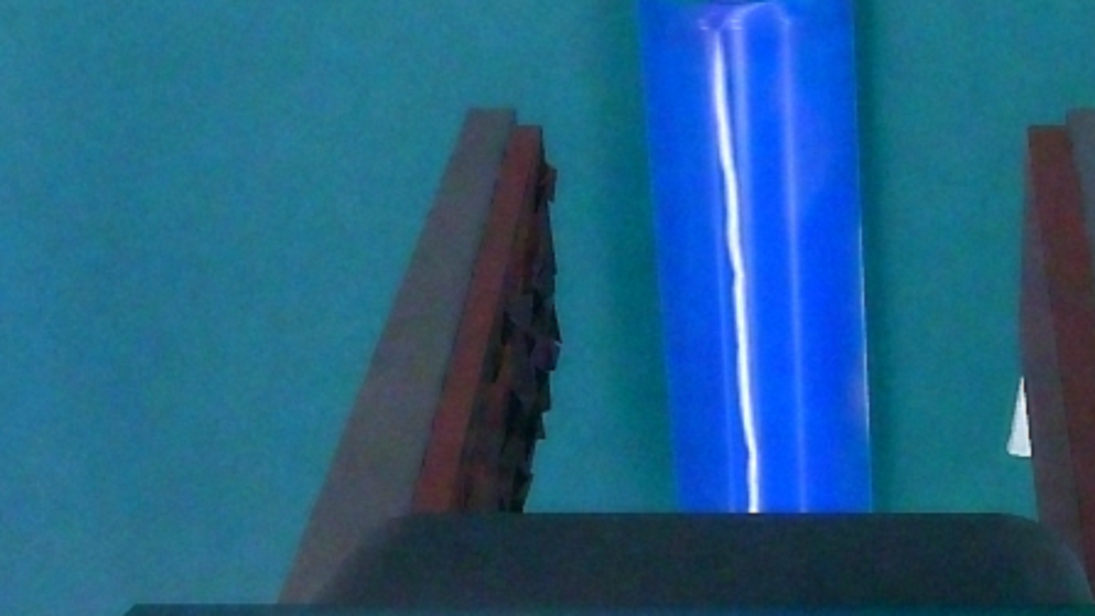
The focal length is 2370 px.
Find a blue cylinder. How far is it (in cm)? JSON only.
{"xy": [735, 163], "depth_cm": 19.5}
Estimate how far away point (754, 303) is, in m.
0.201
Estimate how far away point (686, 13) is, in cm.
19.1
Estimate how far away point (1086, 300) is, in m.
0.152
